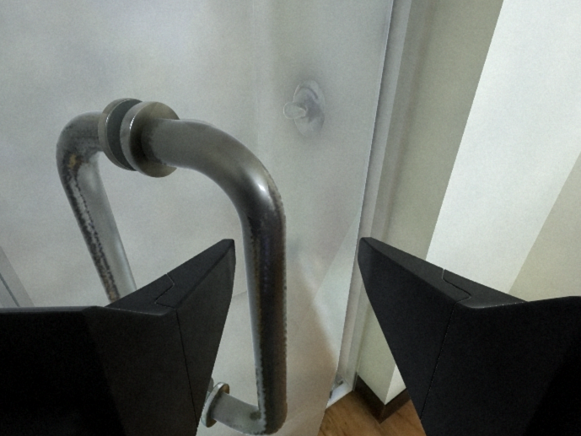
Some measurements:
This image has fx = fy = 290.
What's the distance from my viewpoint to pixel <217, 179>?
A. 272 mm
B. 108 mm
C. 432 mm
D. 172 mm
B. 108 mm
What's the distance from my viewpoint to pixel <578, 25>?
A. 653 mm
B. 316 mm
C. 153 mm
A. 653 mm
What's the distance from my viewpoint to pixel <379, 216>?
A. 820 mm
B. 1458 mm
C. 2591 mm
A. 820 mm
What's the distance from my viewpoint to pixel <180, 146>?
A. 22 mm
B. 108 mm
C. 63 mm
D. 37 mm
B. 108 mm
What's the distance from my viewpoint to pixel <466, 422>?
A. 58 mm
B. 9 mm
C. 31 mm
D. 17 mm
A. 58 mm
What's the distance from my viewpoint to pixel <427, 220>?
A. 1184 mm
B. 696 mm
B. 696 mm
